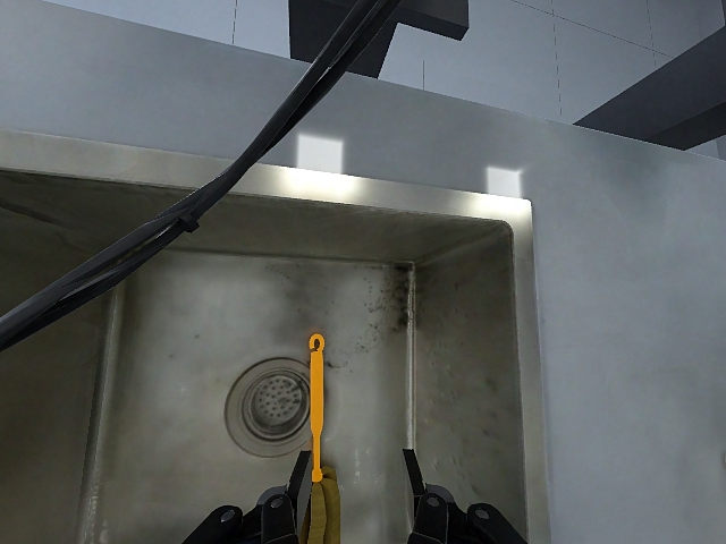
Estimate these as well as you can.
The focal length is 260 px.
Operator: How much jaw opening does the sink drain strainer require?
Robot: 77 mm
